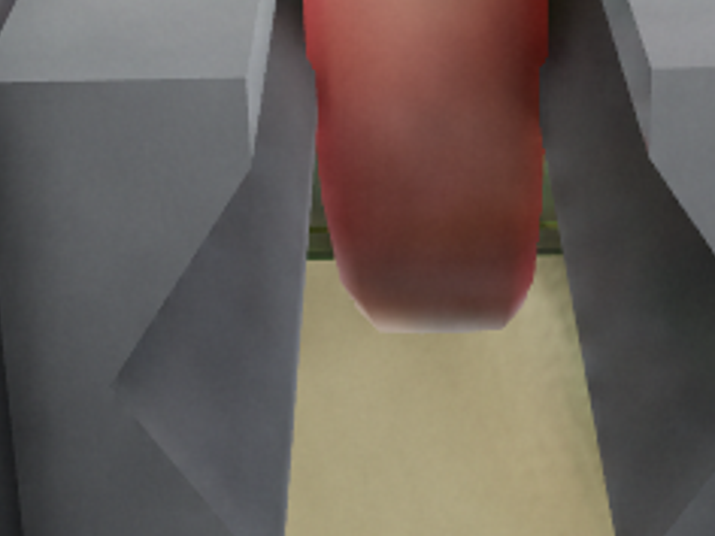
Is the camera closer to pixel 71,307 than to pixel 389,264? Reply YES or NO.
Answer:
YES
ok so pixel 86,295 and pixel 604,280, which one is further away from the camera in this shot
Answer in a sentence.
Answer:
It would be pixel 604,280.
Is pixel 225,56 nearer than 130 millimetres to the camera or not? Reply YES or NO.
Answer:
YES
